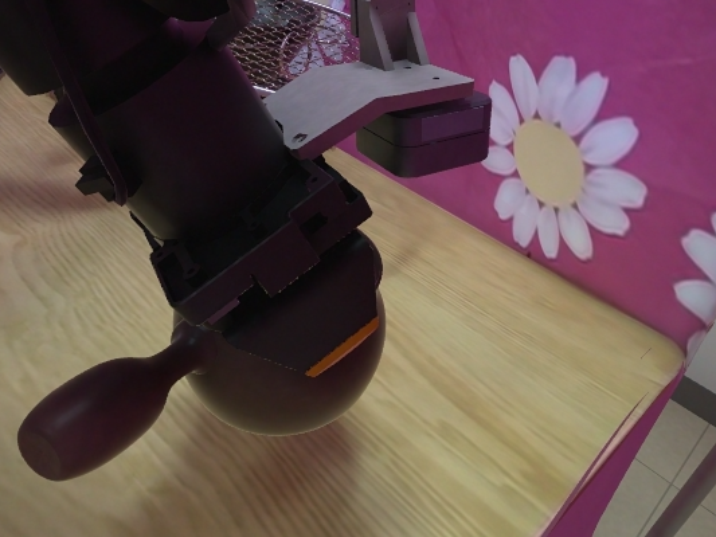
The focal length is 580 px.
The spot at [680, 43] has a depth from the camera of 41.9 cm.
In this image, the depth of the round wire grill located at [333, 11] is roughly 60.0 cm.
Of the spot at [622, 309] and the spot at [296, 388], the one farther from the camera is the spot at [622, 309].
Relative to the spot at [388, 108], the spot at [469, 293] is further back by 33.0 cm.
Looking through the camera, the spot at [218, 227] is about 18.2 cm away.
Seen from the camera, the spot at [69, 279] lies at a depth of 45.5 cm.
Taking depth into account, the spot at [218, 227] and the round wire grill located at [333, 11] are 48.9 cm apart.
